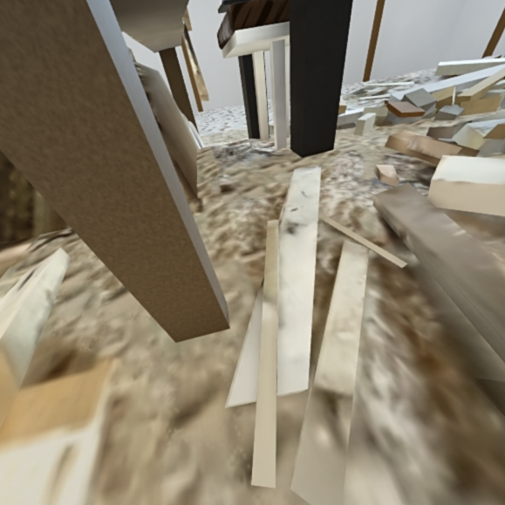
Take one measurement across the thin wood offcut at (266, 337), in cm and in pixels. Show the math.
True span ~ 34.7 cm
Edges: (263, 486), (269, 220)
Span in pixels = sqrt((269 - 263)**2 + (486 - 220)**2) = 266 px
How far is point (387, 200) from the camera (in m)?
0.40
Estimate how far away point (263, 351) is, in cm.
24.1
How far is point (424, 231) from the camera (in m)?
0.31
